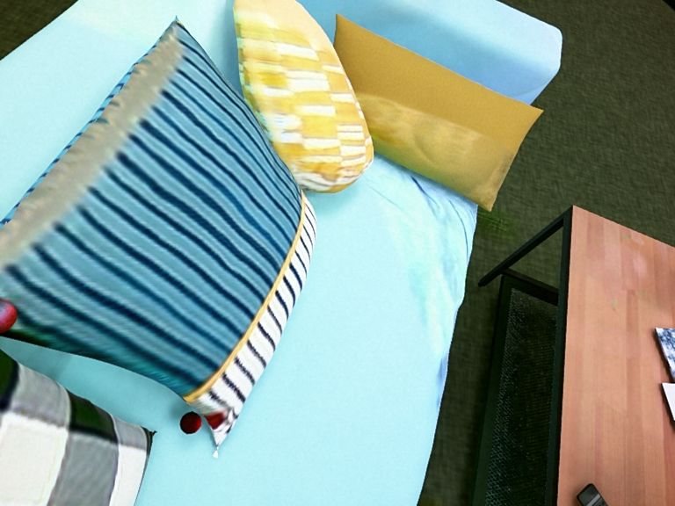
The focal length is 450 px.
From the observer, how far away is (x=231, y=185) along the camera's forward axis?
60.6cm

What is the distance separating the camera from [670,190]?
6.366ft

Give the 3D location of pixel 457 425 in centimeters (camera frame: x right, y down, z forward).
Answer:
(33.9, 48.8, 125.9)

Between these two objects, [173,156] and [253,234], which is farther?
[253,234]

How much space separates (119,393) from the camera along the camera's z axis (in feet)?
2.323

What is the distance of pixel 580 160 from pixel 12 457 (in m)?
2.063

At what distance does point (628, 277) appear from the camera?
1037mm

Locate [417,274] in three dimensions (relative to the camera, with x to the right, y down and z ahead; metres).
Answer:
(0.168, 0.045, 0.939)

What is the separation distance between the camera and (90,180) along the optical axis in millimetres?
485

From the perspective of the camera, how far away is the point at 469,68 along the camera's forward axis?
1.048 metres

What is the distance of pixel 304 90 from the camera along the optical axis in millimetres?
781

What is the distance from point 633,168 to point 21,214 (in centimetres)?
222.2

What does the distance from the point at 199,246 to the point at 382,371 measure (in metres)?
0.434

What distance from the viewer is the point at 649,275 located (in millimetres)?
1055

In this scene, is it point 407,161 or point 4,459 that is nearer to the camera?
point 4,459

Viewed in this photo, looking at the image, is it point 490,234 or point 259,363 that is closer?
point 259,363

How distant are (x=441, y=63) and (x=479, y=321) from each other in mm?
789
